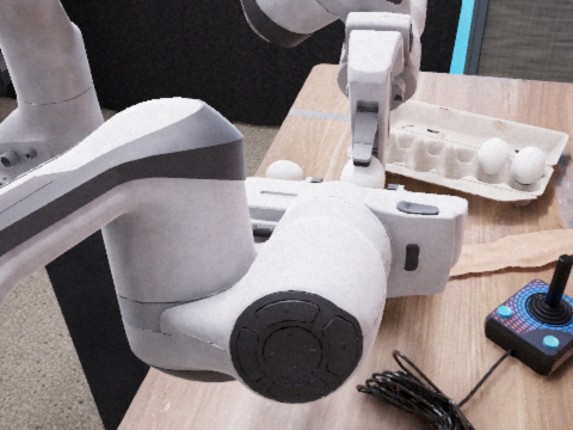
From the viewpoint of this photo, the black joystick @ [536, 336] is 663mm away.
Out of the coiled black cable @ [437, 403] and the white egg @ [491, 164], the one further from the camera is the white egg.
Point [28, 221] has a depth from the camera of 287mm.
